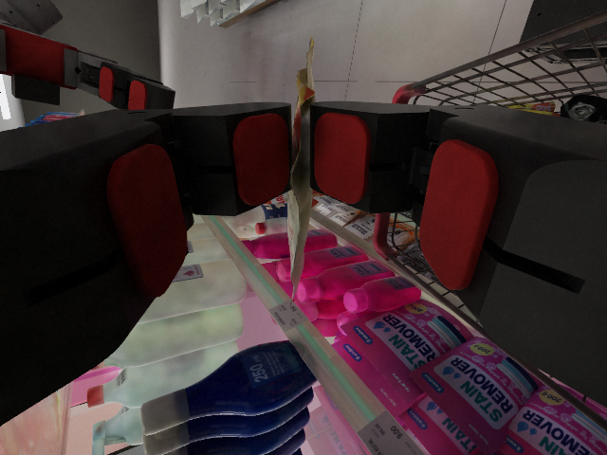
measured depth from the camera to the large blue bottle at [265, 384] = 32.7 cm.
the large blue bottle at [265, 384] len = 13.1 cm.
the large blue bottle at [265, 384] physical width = 7.1 cm.
